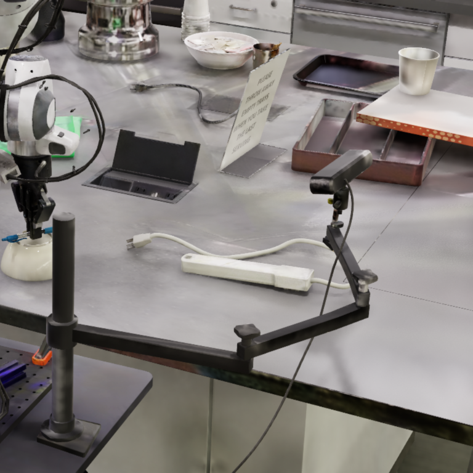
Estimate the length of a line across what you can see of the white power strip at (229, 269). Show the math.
True span ≈ 25.6 cm
Edges: (181, 262), (310, 281)
Apparent span = √((310 − 181)² + (281 − 262)²) = 130 px
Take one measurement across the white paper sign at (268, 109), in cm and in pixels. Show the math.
True span ≈ 31.7 cm
Edges: (246, 177), (289, 48)
Apparent span = √((289 − 246)² + (177 − 48)²) = 136 px
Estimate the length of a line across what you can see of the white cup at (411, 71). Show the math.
True span ≈ 8.6 cm
Edges: (399, 71), (434, 71)
Apparent span = 434 − 399 = 35 px
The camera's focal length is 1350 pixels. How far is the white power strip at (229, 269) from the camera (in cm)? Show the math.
Depth = focal length × true span ÷ apparent span = 1350 × 25.6 ÷ 130 = 265.8 cm
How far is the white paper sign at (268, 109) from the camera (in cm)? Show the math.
Depth = focal length × true span ÷ apparent span = 1350 × 31.7 ÷ 136 = 314.7 cm
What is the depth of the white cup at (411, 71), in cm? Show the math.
Depth = focal length × true span ÷ apparent span = 1350 × 8.6 ÷ 35 = 331.7 cm
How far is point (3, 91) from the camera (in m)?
2.336
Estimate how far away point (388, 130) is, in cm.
329.5
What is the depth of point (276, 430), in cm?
270.9
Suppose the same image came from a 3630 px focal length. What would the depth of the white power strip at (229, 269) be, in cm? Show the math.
Depth = focal length × true span ÷ apparent span = 3630 × 25.6 ÷ 130 = 714.8 cm
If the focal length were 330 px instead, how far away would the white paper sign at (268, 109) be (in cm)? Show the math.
Depth = focal length × true span ÷ apparent span = 330 × 31.7 ÷ 136 = 76.9 cm
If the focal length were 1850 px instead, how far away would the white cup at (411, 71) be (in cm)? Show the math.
Depth = focal length × true span ÷ apparent span = 1850 × 8.6 ÷ 35 = 454.6 cm
